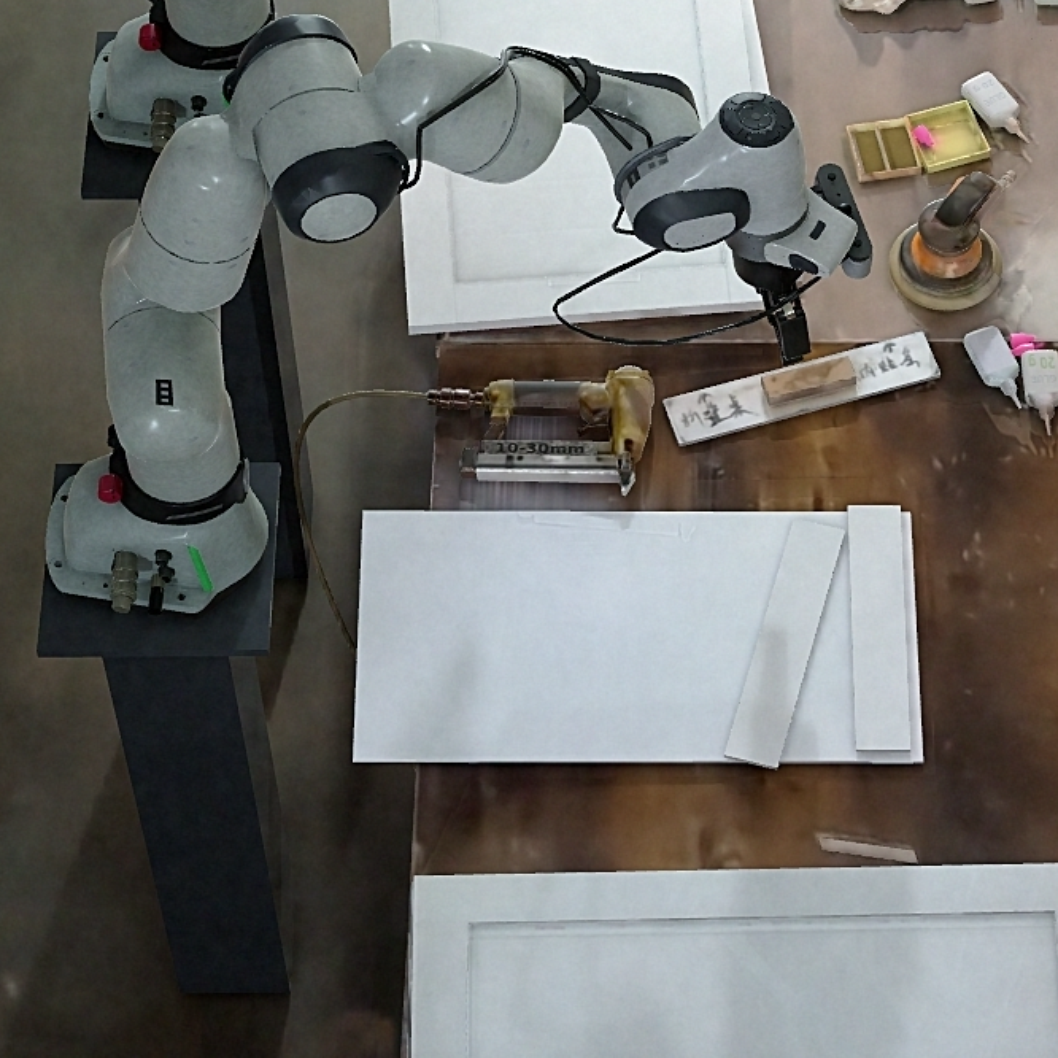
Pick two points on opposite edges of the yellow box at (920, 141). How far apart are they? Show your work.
True size ~ 14.6 cm
Edge pixels: (853, 157), (981, 128)
Size in pixels = sqrt((981 - 853)**2 + (157 - 128)**2) = 131 px
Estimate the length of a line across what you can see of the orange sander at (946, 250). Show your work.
True size ~ 14.4 cm
Edge pixels: (938, 309), (958, 178)
Size in pixels = sqrt((958 - 938)**2 + (309 - 178)**2) = 133 px
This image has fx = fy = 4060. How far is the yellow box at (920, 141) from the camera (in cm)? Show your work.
Distance from the camera = focal length * true size / size in pixels = 4060 * 14.6 / 131 = 452.5 cm
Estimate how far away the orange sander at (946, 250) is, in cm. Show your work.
Distance from the camera = focal length * true size / size in pixels = 4060 * 14.4 / 133 = 439.6 cm
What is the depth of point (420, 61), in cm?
359.6
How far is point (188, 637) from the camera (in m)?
4.075
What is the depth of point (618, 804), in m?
3.978
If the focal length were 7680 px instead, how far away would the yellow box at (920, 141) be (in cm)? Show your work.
Distance from the camera = focal length * true size / size in pixels = 7680 * 14.6 / 131 = 855.9 cm
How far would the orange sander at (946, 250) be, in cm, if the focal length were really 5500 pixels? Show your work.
Distance from the camera = focal length * true size / size in pixels = 5500 * 14.4 / 133 = 595.5 cm
